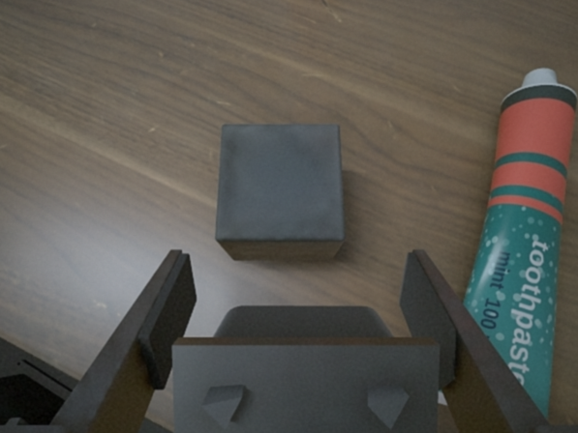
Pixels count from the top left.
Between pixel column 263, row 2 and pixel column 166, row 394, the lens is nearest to pixel column 166, row 394.
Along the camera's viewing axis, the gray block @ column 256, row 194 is fifteen centimetres out.
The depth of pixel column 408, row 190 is twenty centimetres.
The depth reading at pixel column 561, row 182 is seventeen centimetres.
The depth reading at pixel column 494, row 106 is twenty-two centimetres.
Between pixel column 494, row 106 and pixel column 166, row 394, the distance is twenty-five centimetres.
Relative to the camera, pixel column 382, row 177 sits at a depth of twenty centimetres.
